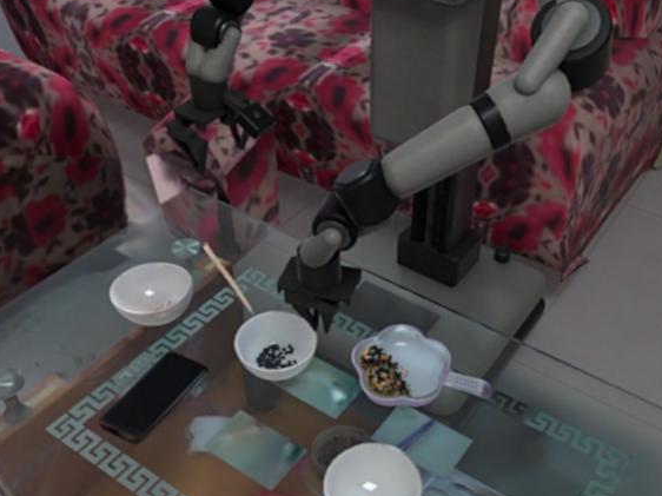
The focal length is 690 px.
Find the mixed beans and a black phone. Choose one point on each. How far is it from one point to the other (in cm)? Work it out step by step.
Mixed beans: pixel (375, 387), depth ≈ 100.7 cm
Black phone: pixel (133, 425), depth ≈ 94.0 cm
Offset across the image ≈ 33.2 cm
Depth offset = 100.7 - 94.0 = 6.7 cm
Straight-line distance = √(offset across the image² + depth offset²) = √(33.2² + 6.7²) = 33.9 cm
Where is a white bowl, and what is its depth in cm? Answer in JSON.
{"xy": [397, 476], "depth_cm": 88.8}
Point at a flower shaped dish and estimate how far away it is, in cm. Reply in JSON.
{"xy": [425, 354], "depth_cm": 106.5}
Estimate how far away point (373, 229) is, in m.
0.82
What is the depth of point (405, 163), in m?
0.77
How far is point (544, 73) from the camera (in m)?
0.73
